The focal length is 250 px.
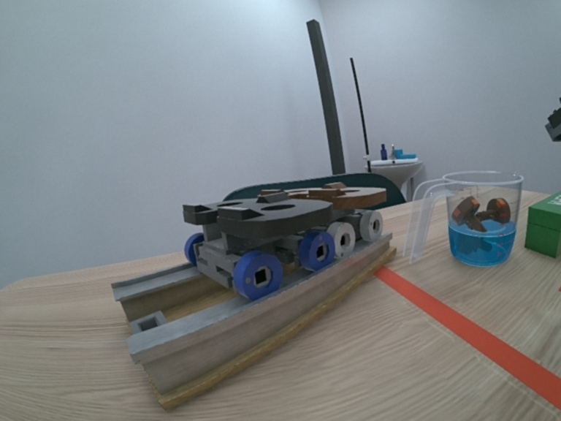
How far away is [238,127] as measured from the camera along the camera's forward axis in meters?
1.402

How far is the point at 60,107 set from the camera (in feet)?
2.167

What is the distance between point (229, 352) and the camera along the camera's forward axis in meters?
0.137

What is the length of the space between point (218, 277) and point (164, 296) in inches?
2.63

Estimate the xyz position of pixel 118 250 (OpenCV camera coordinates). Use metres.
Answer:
(-0.665, 0.164, 0.892)

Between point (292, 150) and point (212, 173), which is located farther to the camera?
point (292, 150)

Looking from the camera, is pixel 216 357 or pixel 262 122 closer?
pixel 216 357

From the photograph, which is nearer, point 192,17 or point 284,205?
point 284,205

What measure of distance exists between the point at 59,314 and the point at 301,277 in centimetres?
29.1

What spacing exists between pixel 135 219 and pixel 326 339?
1026mm

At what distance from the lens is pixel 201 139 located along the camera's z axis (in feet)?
3.981

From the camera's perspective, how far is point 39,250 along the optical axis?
627 millimetres

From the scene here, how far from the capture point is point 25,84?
0.523m

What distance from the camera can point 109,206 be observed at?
2.837 feet

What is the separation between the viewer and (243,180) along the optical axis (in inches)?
56.86

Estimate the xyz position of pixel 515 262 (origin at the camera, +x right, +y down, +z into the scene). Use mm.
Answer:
(238, 53, 176)

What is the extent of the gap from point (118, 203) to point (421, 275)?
105.2 cm

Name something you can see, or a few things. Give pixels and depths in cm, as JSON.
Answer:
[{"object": "clear beaker", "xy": [491, 199], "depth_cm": 16.7}, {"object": "blue wheel", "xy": [251, 270], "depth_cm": 15.0}, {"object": "white wheel", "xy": [374, 230], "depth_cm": 25.4}]
